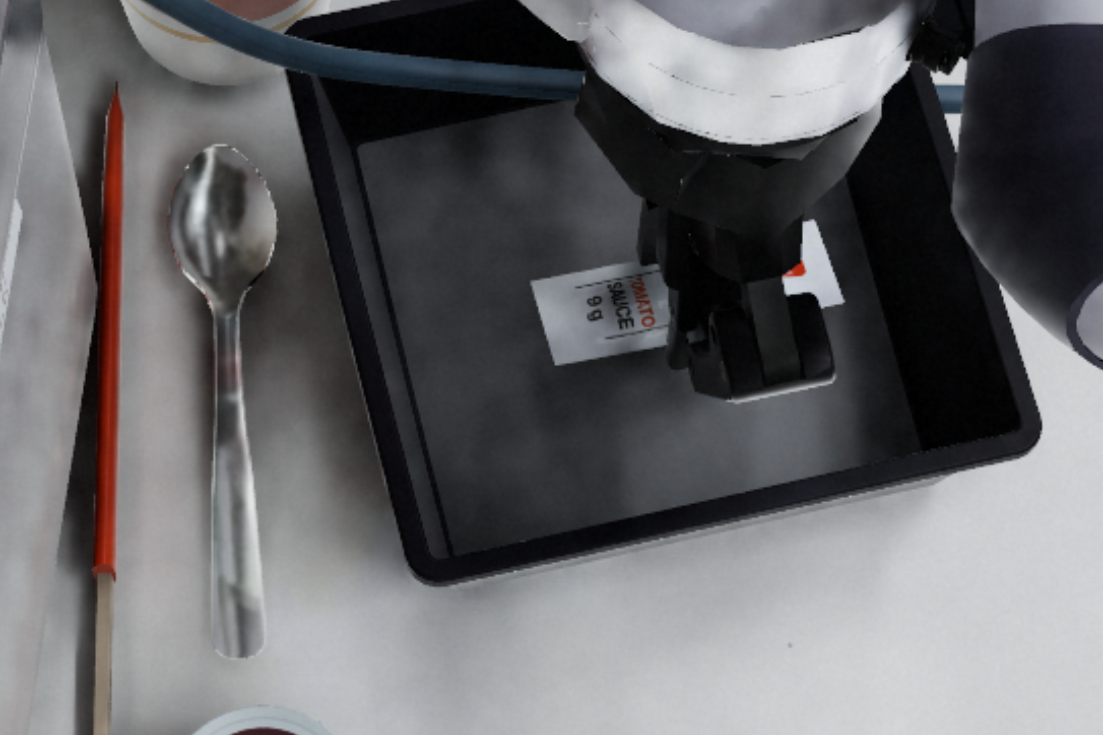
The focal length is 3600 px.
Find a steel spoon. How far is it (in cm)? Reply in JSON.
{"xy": [212, 240], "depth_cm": 101.1}
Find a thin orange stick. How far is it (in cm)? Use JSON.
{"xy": [102, 614], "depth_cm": 96.2}
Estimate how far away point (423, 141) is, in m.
1.027
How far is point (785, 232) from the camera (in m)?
0.871
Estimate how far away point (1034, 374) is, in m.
1.020
